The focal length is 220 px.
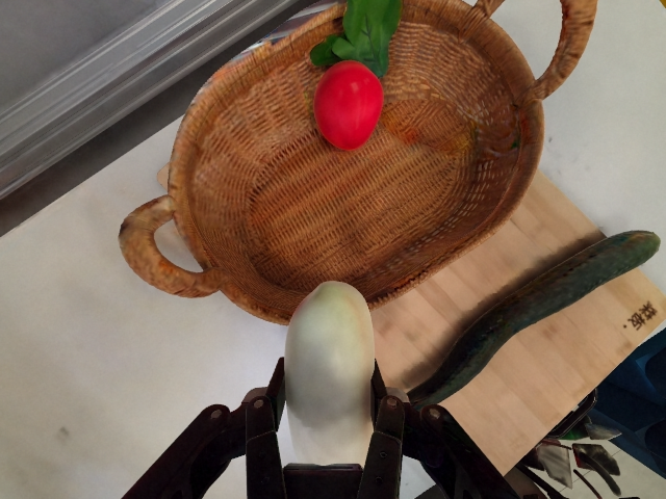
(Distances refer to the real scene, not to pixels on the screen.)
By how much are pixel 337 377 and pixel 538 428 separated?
0.33 m

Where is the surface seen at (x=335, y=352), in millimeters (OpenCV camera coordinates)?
(1, 55, 117)

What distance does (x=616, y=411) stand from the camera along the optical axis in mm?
581

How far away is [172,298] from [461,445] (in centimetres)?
34.2

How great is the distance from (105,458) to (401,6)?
0.64 metres

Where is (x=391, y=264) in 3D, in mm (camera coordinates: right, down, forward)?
(69, 18, 259)

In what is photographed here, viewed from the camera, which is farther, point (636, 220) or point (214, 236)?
point (636, 220)

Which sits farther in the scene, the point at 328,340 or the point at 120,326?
the point at 120,326

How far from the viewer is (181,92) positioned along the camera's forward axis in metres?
0.47

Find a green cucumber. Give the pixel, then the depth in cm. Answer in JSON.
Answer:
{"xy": [529, 306], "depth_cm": 24.2}

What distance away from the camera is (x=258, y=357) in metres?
0.30

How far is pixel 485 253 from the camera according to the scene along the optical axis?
276mm

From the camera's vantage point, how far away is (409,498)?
0.946 ft

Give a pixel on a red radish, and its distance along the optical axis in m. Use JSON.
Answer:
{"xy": [346, 105], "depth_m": 0.211}

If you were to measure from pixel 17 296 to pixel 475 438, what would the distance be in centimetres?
62.9

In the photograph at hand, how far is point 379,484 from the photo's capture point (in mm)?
74

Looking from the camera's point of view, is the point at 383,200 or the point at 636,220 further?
the point at 636,220

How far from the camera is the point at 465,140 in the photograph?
10.70 inches

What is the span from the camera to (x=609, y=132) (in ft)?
0.98
